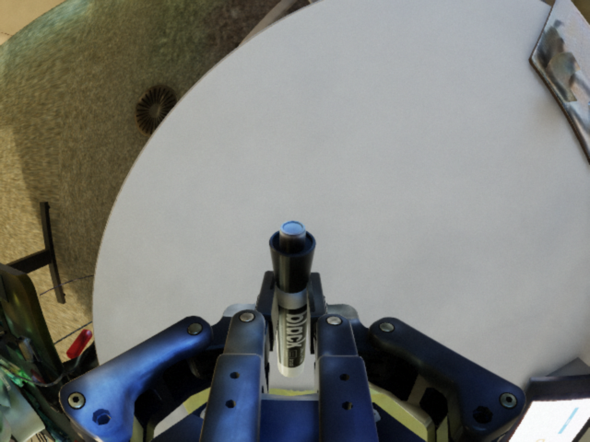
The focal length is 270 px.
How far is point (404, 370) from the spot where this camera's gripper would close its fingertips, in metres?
0.069

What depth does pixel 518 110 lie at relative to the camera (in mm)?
187

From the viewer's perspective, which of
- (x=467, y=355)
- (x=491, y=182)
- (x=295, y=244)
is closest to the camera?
(x=295, y=244)

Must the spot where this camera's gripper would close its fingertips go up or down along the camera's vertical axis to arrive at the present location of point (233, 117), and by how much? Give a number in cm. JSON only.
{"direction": "up", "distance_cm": 12.3}

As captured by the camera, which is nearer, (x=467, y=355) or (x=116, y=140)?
(x=467, y=355)

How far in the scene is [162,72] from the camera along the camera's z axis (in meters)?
0.879

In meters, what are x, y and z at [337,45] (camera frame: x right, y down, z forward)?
(0.037, -0.152, 0.194)

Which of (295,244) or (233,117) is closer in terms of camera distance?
(295,244)

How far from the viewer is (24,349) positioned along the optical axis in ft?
0.781

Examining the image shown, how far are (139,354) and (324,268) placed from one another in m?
0.185

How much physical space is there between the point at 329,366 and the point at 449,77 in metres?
0.249

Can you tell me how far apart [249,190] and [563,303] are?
43.3 cm

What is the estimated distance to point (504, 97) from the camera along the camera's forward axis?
0.612 ft

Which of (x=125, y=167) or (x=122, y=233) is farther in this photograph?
(x=125, y=167)

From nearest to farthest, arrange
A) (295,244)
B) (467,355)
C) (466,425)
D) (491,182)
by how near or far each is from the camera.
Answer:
(466,425) < (295,244) < (491,182) < (467,355)

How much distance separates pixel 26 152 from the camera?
999mm

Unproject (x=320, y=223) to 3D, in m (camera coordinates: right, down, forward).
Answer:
(0.022, 0.002, 0.226)

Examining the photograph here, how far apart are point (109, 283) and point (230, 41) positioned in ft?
3.141

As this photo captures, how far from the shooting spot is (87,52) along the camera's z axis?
34.14 inches

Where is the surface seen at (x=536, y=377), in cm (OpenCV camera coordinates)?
(36.9, 23.9, 23.7)

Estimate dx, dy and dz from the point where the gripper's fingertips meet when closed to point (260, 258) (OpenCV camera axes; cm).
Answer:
(-3.0, 0.0, 10.4)

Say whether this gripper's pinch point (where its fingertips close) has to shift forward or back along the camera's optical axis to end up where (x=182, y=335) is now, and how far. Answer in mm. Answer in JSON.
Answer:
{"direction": "back", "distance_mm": 56}

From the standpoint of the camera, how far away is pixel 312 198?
22.2cm

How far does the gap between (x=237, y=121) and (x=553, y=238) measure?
1.205 feet

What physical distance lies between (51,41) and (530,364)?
2313 millimetres

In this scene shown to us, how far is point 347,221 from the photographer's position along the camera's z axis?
224 millimetres

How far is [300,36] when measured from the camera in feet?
0.639
